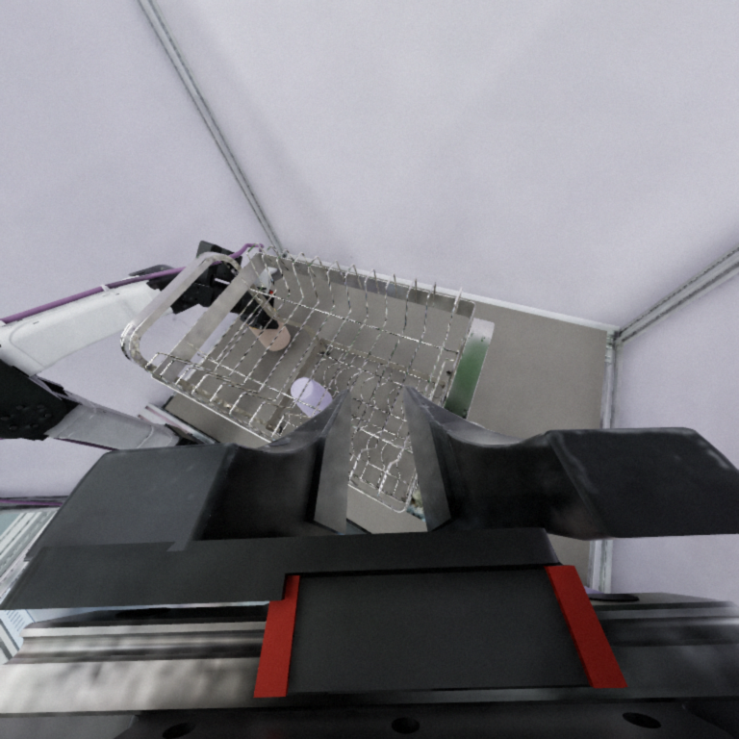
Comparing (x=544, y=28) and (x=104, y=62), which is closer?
(x=544, y=28)

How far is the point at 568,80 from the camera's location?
14.06 inches

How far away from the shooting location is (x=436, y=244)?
26.73 inches

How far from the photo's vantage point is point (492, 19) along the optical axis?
34.1 cm

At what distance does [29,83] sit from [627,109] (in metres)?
1.018

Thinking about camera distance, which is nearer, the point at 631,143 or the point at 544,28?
the point at 544,28

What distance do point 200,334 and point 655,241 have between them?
864mm

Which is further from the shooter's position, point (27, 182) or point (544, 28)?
point (27, 182)

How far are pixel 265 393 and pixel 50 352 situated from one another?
16.50 inches

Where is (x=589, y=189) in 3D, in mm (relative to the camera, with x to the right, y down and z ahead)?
(421, -346, 447)

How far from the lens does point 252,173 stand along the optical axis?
2.425ft

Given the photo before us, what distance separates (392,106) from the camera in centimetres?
46.7

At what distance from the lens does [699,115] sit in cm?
33.6

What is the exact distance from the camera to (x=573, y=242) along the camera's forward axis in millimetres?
530

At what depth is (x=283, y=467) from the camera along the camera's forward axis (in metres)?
0.048

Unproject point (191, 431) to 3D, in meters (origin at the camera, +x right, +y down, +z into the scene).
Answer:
(-0.513, 0.179, 0.675)

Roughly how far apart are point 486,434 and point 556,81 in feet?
1.992

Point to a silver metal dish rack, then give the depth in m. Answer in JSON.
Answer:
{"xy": [462, 396], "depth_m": 0.191}
